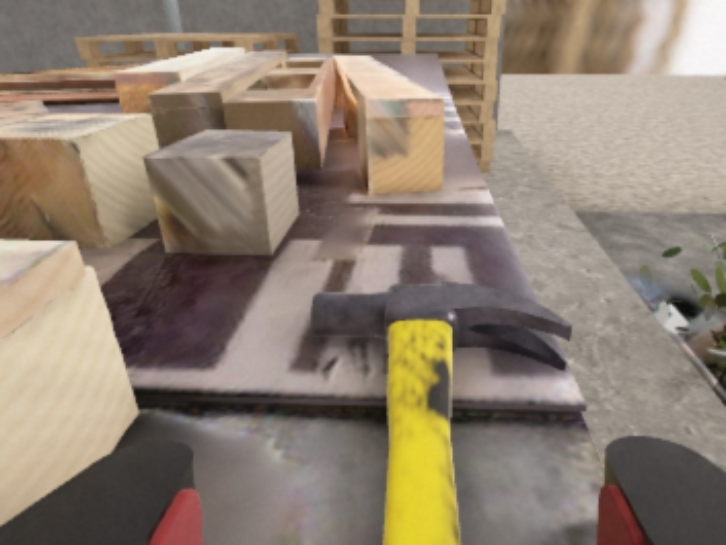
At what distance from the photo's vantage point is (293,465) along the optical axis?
0.192 meters

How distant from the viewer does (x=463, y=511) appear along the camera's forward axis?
16.9 cm

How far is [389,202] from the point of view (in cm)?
43.7

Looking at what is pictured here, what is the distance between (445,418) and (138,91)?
583mm

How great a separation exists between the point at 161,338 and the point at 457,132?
547 millimetres

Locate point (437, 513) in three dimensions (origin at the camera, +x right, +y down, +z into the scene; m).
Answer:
(0.023, 0.070, 0.144)

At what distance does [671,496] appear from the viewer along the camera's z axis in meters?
0.103

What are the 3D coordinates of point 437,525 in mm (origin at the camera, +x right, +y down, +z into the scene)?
(23, 72, 141)

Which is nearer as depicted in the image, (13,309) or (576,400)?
(13,309)

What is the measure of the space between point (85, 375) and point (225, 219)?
0.171 m

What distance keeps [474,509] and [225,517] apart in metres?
0.086

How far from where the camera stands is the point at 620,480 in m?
0.110

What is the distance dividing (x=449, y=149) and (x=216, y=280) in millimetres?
388

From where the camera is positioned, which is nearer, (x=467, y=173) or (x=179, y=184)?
(x=179, y=184)

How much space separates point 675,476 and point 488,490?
0.253 ft

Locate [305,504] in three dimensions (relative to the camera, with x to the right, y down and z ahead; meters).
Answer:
(-0.018, 0.081, 0.178)

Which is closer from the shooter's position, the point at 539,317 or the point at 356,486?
the point at 356,486

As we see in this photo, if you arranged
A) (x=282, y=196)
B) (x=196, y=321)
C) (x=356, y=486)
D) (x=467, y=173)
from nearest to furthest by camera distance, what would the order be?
(x=356, y=486), (x=196, y=321), (x=282, y=196), (x=467, y=173)

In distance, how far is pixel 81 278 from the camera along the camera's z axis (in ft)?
0.583

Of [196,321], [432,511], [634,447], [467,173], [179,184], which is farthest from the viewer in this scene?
[467,173]

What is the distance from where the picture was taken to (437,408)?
0.180m

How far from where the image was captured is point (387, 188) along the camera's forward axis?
17.83 inches

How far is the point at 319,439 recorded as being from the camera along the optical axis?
203 mm
